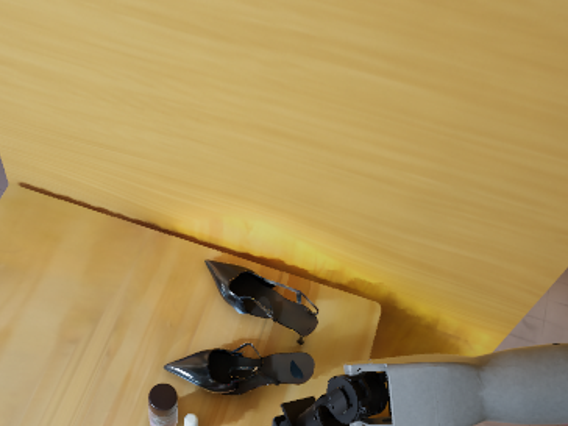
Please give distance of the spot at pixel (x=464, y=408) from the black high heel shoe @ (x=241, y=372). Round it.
The spot at pixel (x=464, y=408) and the black high heel shoe @ (x=241, y=372) are 0.5 metres apart.
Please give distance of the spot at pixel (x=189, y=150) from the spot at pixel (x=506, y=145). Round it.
The spot at pixel (x=189, y=150) and the spot at pixel (x=506, y=145) are 0.5 metres apart.
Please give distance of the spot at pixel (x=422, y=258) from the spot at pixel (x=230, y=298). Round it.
The spot at pixel (x=422, y=258) and the spot at pixel (x=230, y=298) are 0.4 metres apart.
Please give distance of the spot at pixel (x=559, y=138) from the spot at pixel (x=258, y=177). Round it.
The spot at pixel (x=559, y=138) and the spot at pixel (x=258, y=177) are 0.5 metres apart.
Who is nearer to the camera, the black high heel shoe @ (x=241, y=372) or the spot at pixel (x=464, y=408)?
The nearer to the camera, of the black high heel shoe @ (x=241, y=372) and the spot at pixel (x=464, y=408), is the spot at pixel (x=464, y=408).
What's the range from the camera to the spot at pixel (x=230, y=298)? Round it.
The distance between the lens and the spot at pixel (x=230, y=298) is 1.5 metres.
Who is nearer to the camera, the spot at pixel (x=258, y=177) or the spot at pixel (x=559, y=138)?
Of the spot at pixel (x=559, y=138) and the spot at pixel (x=258, y=177), the one nearer the lens is the spot at pixel (x=559, y=138).
